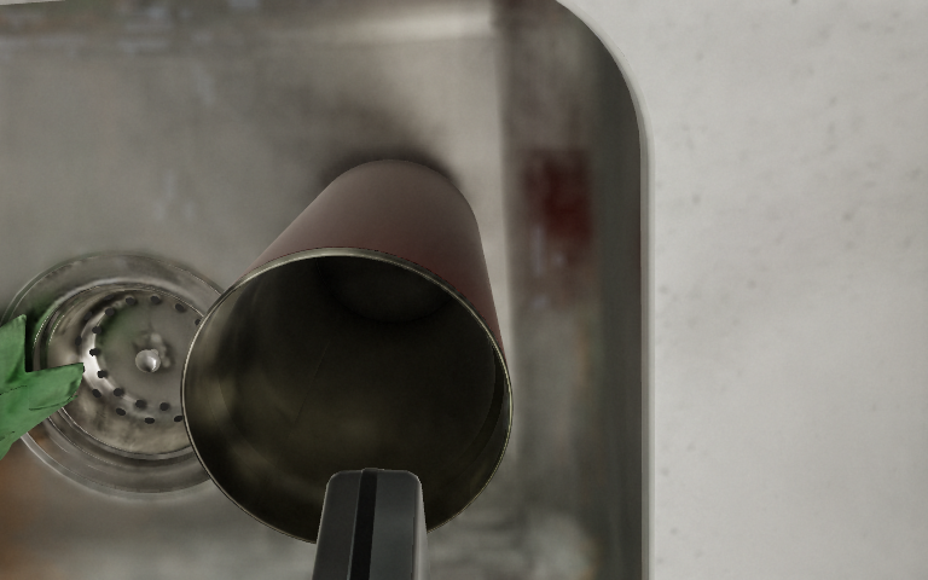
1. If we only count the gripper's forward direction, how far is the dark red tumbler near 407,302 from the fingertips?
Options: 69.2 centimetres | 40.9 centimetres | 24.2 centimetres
24.2 centimetres
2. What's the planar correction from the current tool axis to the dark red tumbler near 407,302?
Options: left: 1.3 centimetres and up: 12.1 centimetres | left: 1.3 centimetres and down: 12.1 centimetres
left: 1.3 centimetres and down: 12.1 centimetres
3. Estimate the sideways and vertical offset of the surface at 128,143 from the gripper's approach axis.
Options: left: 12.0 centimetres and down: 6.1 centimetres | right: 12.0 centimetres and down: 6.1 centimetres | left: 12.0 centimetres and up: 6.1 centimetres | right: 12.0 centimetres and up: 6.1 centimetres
left: 12.0 centimetres and down: 6.1 centimetres
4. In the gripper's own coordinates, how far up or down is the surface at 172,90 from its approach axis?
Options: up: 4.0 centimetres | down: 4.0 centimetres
down: 4.0 centimetres
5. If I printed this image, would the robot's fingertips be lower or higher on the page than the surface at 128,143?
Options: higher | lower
lower
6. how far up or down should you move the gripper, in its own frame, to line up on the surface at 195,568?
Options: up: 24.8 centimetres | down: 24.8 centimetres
down: 24.8 centimetres
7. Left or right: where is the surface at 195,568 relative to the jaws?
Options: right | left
left
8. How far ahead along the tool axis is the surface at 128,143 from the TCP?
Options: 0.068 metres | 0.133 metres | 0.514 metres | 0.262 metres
0.262 metres
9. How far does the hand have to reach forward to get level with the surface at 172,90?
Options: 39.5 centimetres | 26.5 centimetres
26.5 centimetres
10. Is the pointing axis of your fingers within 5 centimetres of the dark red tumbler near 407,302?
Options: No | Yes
No
